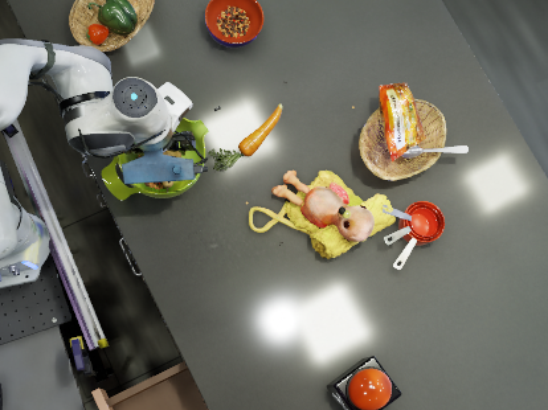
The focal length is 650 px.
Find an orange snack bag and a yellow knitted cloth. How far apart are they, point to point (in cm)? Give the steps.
Orange snack bag: pixel (399, 142), depth ≈ 145.4 cm
Yellow knitted cloth: pixel (334, 241), depth ≈ 139.1 cm
Difference across the image ≈ 27.2 cm
Depth difference = 145.4 - 139.1 = 6.3 cm
Distance = √(difference across the image² + depth difference²) = √(27.2² + 6.3²) = 27.9 cm
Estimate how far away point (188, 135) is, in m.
1.242
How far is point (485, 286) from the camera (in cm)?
147.7
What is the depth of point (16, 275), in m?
1.453
